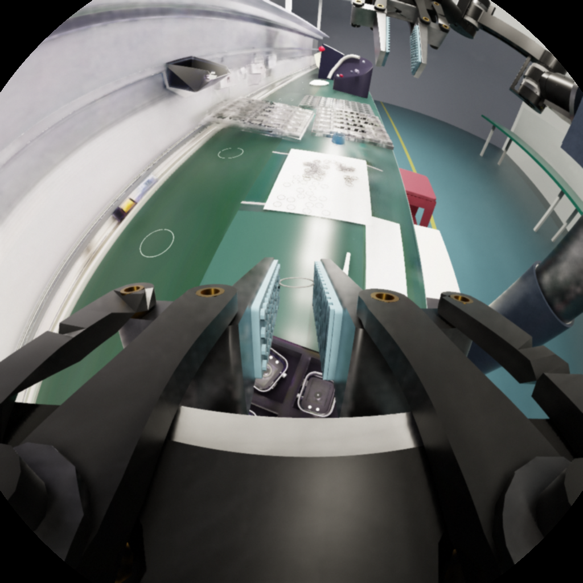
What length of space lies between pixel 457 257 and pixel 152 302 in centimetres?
188.1

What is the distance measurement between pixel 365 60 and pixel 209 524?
1875 mm

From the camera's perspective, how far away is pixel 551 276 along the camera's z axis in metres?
0.25

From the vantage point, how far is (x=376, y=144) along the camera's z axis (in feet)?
2.29

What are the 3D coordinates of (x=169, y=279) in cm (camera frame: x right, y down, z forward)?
(-20.6, -2.0, 37.6)

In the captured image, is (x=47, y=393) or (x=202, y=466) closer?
(x=202, y=466)

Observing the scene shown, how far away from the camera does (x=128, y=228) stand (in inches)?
17.58

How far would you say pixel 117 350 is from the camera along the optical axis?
0.993 ft

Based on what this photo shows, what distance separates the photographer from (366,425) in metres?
0.02

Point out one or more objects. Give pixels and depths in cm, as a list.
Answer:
- white paper sheet (350, 199): 50.5 cm
- clear plastic blister tray (356, 131): 73.4 cm

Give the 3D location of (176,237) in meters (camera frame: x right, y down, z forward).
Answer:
(-0.223, -0.105, 0.429)

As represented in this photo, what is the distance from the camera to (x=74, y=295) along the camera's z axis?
0.34 meters

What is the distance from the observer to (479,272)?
1390 millimetres

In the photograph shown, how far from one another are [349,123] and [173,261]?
82.7cm

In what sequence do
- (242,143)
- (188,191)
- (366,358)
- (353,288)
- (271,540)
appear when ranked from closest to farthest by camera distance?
(271,540) → (366,358) → (353,288) → (188,191) → (242,143)

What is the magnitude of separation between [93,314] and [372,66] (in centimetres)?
181.9

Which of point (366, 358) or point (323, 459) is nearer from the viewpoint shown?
point (323, 459)

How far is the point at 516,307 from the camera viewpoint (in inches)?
13.15
